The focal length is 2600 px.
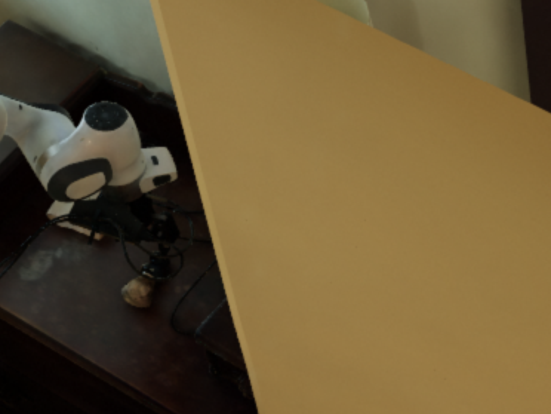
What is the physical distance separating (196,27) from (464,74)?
1.423 ft

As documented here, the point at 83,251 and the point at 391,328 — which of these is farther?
the point at 83,251

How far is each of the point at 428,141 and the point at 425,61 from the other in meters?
0.139

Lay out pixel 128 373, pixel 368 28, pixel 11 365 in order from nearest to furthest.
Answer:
pixel 368 28 → pixel 128 373 → pixel 11 365

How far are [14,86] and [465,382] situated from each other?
1.718 m

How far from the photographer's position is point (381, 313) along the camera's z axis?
10.679 feet

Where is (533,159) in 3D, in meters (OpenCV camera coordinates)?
(0.273, -0.050, 2.767)

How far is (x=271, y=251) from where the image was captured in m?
3.338

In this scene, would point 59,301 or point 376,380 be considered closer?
point 376,380

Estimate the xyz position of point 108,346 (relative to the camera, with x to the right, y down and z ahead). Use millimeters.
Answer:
(-287, 240, 4479)

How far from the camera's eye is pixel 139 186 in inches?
170.37

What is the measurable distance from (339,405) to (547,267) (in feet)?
2.275

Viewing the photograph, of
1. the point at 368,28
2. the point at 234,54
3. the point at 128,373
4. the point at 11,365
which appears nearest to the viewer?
the point at 368,28

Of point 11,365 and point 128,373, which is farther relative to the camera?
point 11,365

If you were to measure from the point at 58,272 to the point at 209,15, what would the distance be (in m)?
1.650

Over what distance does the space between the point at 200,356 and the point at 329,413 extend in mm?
886

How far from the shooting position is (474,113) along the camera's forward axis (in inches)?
109.51

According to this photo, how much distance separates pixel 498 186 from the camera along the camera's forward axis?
2.853 meters

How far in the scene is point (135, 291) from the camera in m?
4.493

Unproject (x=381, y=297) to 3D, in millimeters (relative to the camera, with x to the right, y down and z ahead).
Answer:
(131, 112, 3224)

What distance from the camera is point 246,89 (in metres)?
3.080

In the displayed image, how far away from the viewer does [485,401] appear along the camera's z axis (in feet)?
10.611

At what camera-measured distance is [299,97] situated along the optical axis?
3.008 metres
